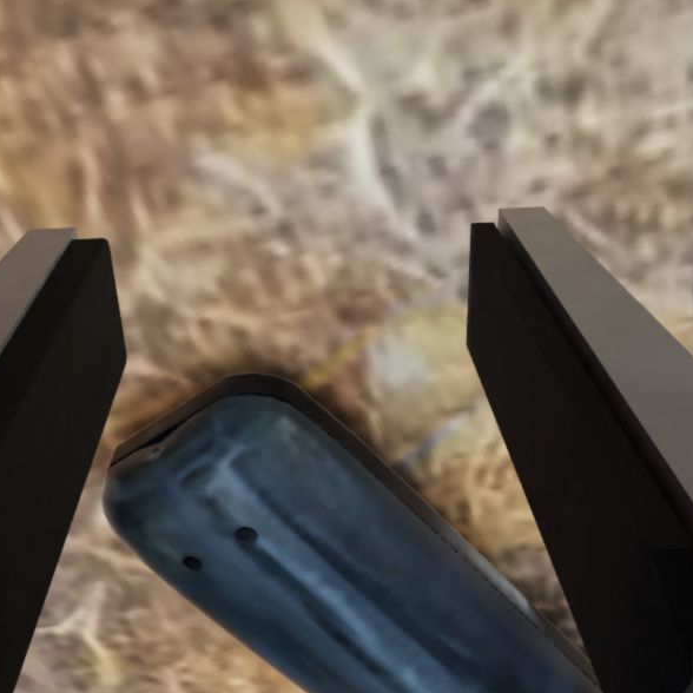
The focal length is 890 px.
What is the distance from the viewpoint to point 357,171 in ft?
0.430

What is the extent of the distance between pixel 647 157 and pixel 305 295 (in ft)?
0.183

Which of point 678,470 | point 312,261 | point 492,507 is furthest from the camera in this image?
point 492,507

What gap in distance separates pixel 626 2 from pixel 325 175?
0.046 m

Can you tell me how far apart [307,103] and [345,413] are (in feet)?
0.190

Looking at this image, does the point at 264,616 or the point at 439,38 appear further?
the point at 264,616

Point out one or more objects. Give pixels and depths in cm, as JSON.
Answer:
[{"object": "dark remote control", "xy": [258, 553], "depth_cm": 14.7}]

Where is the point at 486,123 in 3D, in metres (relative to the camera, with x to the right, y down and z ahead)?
(0.020, -0.031, 0.126)

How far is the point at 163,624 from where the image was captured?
0.200m

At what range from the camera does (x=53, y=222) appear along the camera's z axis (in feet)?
0.453

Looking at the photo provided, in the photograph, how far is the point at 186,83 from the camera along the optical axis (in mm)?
124

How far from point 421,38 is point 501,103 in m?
0.015

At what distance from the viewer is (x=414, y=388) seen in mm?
156

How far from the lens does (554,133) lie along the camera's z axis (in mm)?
126

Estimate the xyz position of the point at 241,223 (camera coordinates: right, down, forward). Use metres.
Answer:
(-0.016, -0.019, 0.137)

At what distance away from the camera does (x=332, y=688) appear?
6.56 inches

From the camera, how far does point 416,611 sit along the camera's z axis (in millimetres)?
157

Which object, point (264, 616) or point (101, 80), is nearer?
point (101, 80)
